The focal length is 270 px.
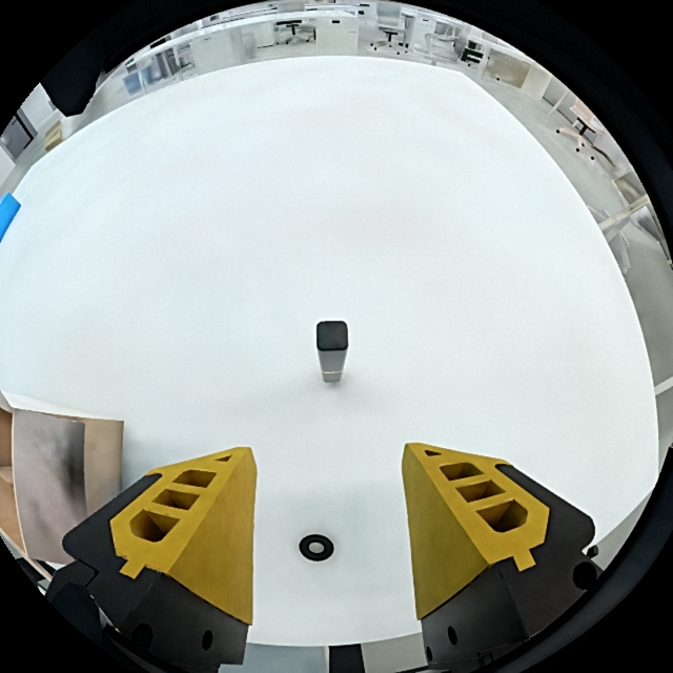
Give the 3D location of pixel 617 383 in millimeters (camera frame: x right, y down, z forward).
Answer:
(371, 62, 212)

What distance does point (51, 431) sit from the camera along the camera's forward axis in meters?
0.091

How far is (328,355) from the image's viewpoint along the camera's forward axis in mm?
128

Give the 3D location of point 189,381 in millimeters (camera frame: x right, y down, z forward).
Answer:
(-128, 39, 209)

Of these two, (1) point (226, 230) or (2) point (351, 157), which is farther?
(2) point (351, 157)

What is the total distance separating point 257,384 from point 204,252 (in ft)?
0.498

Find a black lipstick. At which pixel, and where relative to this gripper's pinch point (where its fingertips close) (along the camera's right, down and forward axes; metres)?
(339, 344), offset (0.004, -0.039, 0.031)

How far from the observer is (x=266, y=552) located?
166mm

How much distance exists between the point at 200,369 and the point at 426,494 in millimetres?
208

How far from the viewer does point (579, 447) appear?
0.191 m

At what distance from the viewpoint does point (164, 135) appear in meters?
0.345

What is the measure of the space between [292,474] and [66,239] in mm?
507

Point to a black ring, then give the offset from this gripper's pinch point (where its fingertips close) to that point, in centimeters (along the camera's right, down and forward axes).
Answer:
(313, 538), offset (-1.5, 11.4, 7.7)

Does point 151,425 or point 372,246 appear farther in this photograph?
point 372,246

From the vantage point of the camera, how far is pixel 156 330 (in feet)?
0.731

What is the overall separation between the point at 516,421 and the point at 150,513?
267mm

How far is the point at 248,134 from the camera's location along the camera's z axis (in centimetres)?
32.5

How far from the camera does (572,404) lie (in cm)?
20.6
